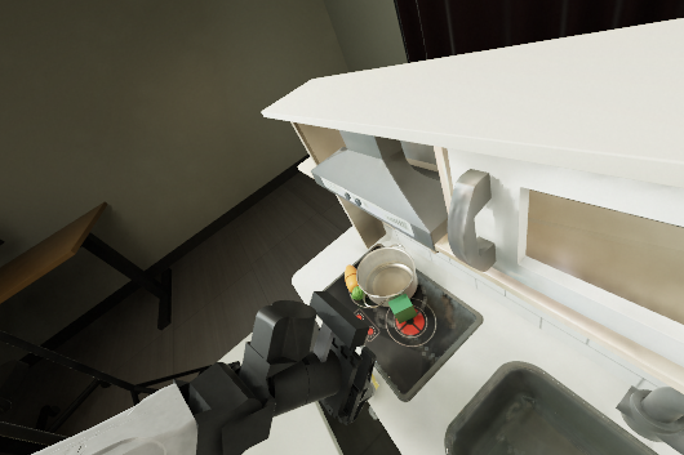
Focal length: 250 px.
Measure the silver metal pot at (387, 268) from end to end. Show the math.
True size ≈ 11.7 cm
Endpoints: (358, 285), (415, 267)
Size in the image = √((415 − 358)² + (285 − 267)²) = 60 px
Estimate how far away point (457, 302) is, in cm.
46.0
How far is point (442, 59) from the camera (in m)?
0.259
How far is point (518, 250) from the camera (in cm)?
18.1
